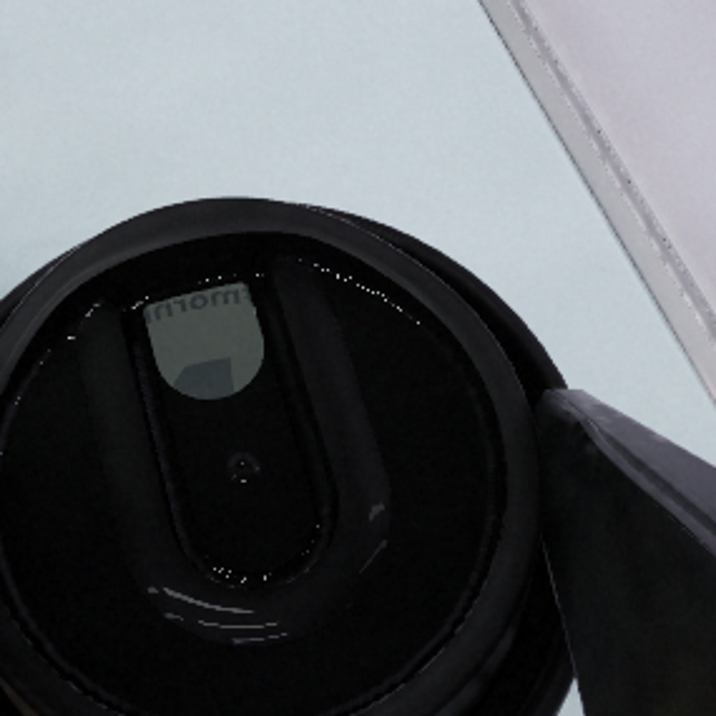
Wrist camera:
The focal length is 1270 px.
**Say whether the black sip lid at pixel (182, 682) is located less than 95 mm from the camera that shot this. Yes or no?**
No.

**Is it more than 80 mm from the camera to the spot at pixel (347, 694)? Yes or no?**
Yes.

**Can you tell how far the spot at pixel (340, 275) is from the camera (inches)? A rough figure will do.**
Its depth is about 6 in.

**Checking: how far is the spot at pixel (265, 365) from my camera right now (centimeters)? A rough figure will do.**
Roughly 16 cm from the viewpoint.

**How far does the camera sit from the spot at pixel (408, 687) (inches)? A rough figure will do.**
5 in, roughly.

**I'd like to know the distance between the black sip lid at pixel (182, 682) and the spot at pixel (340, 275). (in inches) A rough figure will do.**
2 in or so.

